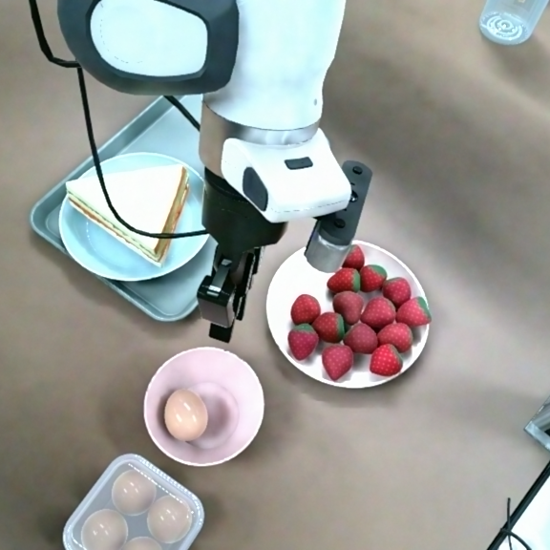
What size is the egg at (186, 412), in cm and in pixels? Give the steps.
Physical size ≈ 5.0 cm
Edges: (186, 389), (186, 440)
Apparent size = 440 − 389 = 51 px
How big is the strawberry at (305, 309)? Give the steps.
Physical size ≈ 3.4 cm
Edges: (305, 293), (305, 323)
Apparent size = 323 − 293 = 30 px
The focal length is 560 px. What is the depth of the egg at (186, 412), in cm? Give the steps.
Depth = focal length × physical size / apparent size = 560 × 5.0 / 51 = 54.9 cm
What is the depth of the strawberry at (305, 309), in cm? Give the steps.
Depth = focal length × physical size / apparent size = 560 × 3.4 / 30 = 63.5 cm
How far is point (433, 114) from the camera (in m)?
0.81
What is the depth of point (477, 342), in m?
0.65
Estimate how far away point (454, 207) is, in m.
0.74
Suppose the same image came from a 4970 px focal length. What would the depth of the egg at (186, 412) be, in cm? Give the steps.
Depth = focal length × physical size / apparent size = 4970 × 5.0 / 51 = 487.3 cm
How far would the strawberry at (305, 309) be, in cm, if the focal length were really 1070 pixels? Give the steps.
Depth = focal length × physical size / apparent size = 1070 × 3.4 / 30 = 121.3 cm
